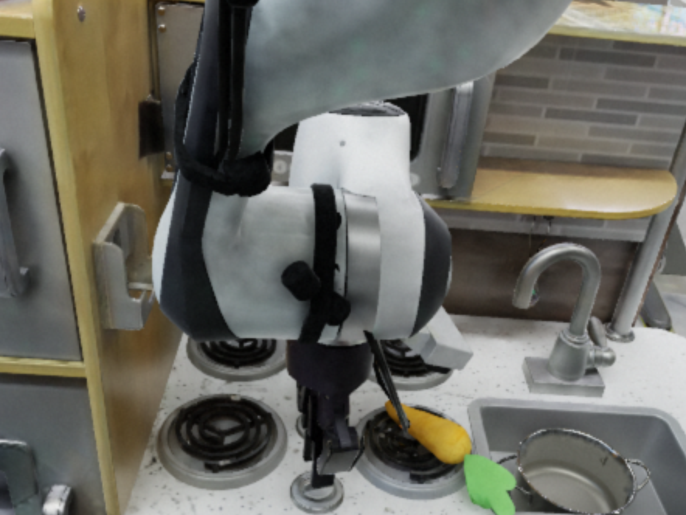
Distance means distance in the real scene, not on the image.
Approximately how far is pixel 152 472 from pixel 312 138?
0.41m

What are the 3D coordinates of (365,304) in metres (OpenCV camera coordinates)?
(0.013, 0.028, 0.416)

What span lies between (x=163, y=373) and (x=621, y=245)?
603mm

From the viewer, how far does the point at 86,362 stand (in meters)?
0.55

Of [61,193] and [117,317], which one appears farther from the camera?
[117,317]

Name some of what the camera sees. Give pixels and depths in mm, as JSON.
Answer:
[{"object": "silver pot", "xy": [590, 487], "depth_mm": 814}, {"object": "yellow-orange toy vegetable", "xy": [441, 436], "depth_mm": 702}, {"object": "tap spout", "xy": [536, 266], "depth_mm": 778}]

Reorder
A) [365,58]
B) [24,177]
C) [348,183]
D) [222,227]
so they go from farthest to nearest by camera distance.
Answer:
[24,177], [348,183], [222,227], [365,58]

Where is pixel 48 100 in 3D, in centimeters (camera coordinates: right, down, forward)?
(-18.1, -9.6, 45.1)

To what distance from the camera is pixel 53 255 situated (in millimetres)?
507

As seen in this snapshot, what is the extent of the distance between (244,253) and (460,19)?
19.6 centimetres

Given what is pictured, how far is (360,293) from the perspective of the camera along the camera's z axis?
1.355 ft

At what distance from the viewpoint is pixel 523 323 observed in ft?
3.25

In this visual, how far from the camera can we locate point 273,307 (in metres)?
0.41

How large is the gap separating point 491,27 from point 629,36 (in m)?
0.47

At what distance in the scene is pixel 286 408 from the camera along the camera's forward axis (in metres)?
0.80

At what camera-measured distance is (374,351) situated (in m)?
0.44

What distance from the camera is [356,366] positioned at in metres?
0.57

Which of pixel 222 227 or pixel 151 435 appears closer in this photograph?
pixel 222 227
